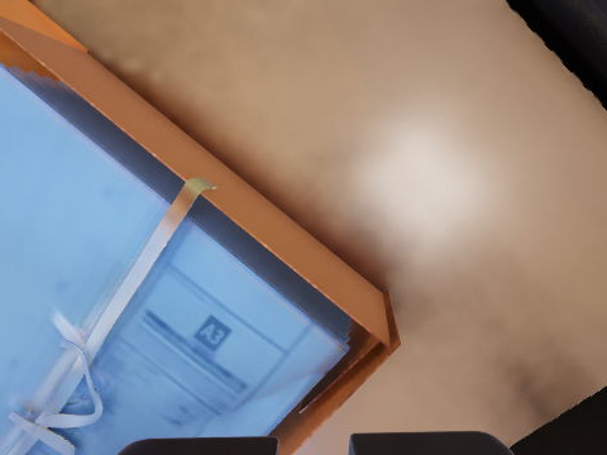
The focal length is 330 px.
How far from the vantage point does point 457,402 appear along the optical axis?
0.184 metres

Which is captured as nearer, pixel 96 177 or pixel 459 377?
pixel 96 177

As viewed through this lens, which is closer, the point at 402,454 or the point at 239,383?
the point at 402,454

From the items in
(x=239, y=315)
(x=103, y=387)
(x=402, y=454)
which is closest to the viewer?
(x=402, y=454)

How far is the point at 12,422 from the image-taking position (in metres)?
0.180

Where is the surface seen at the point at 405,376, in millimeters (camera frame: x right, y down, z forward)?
(59, 85, 188)

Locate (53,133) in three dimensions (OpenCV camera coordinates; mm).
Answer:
(-106, -40, 145)

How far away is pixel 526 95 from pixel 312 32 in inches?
4.32

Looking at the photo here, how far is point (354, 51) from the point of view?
16.7 cm

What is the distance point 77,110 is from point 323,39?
0.403 feet

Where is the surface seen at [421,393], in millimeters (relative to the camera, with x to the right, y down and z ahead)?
(68, 96, 187)

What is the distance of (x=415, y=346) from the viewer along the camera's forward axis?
0.604 ft

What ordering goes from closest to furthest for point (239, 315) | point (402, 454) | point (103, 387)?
point (402, 454) < point (239, 315) < point (103, 387)

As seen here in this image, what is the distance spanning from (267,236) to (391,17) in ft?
0.408

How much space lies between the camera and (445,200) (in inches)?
6.65

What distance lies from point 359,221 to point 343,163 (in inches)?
1.28

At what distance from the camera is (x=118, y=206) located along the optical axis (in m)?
0.146

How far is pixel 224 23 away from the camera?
0.178 meters

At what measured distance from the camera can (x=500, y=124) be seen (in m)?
0.158

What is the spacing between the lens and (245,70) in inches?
7.05

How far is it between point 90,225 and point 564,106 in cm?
22.6

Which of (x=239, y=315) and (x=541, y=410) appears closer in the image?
(x=239, y=315)

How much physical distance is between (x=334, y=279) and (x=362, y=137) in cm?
7.7
